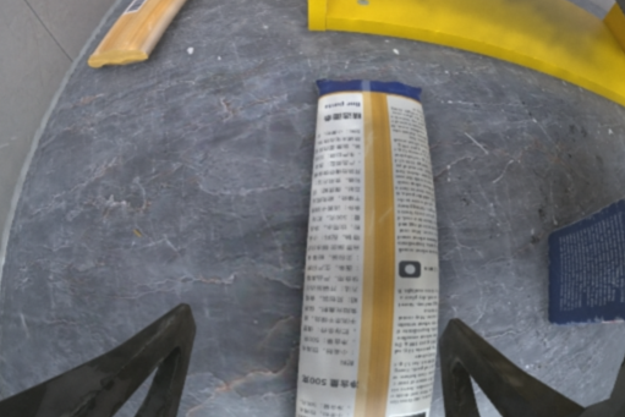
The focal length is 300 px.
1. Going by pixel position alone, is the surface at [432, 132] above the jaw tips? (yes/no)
Yes.
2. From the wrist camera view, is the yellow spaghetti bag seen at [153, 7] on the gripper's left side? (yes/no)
yes
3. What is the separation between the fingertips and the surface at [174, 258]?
From the fingertips, the distance to the surface at [174, 258] comes to 0.121 m.
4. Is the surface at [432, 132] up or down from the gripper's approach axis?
For pointing at the surface at [432, 132], the required vertical shift in the gripper frame is up.
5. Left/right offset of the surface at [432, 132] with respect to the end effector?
The sideways correction needed to align the end effector with the surface at [432, 132] is 0.080 m right.
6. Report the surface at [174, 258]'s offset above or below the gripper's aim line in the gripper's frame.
The up/down move of the end effector in its own frame that lines it up with the surface at [174, 258] is 0.033 m down.
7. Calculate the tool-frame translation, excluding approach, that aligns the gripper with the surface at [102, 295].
The alignment correction needed for the surface at [102, 295] in the gripper frame is 0.148 m left and 0.054 m down.
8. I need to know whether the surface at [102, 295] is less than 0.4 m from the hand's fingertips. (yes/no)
yes
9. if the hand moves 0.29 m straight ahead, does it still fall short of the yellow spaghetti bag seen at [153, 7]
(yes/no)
no
